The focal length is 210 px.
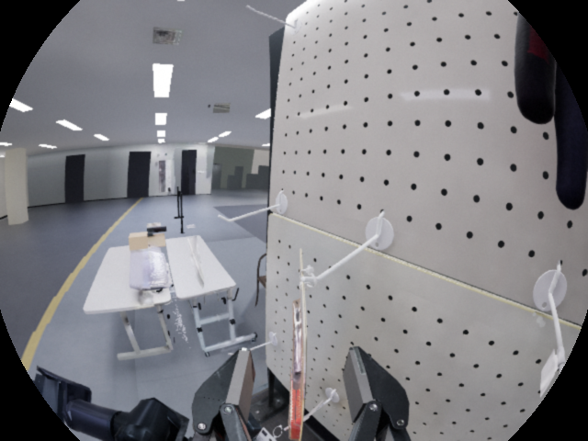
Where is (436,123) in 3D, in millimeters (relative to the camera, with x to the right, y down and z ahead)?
(120, -81, 136)

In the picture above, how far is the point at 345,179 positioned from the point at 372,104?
0.09 m

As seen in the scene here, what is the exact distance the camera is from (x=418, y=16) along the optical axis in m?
0.11

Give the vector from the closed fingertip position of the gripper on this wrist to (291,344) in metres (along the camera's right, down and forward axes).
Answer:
(-0.007, 0.145, 0.237)

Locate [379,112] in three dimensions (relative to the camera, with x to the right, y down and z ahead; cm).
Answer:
(8.5, -10.7, 17.9)

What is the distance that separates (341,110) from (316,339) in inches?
12.47

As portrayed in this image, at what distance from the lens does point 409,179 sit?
0.547ft

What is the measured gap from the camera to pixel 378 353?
198 mm

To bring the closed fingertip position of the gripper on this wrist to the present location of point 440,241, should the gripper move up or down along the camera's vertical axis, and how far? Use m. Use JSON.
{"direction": "up", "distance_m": 0.068}

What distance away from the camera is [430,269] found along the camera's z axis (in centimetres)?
15.6

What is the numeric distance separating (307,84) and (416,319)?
31.7 cm

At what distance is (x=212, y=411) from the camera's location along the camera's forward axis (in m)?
0.06

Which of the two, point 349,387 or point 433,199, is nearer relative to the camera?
point 349,387

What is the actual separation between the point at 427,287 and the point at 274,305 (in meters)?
0.29

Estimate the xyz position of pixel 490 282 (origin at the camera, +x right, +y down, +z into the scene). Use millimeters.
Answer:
(155, 49, 111)

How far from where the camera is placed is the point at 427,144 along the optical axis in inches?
5.80

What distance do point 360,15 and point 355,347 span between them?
0.34 metres

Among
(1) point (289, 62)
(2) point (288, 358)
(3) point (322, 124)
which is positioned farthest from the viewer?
(2) point (288, 358)

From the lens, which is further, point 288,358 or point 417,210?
point 288,358

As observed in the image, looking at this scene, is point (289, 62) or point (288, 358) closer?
point (289, 62)

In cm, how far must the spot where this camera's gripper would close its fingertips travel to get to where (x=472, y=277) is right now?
14.8

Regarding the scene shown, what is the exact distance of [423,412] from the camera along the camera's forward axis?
0.14 meters

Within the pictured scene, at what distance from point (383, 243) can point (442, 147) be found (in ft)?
0.35

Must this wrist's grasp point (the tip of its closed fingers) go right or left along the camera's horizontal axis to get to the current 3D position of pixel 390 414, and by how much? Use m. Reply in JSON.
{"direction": "right", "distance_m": 0.038}

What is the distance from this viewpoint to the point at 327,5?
0.20 meters

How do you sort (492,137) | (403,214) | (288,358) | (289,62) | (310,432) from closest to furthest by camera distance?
(492,137), (403,214), (289,62), (288,358), (310,432)

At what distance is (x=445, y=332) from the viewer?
14.0 centimetres
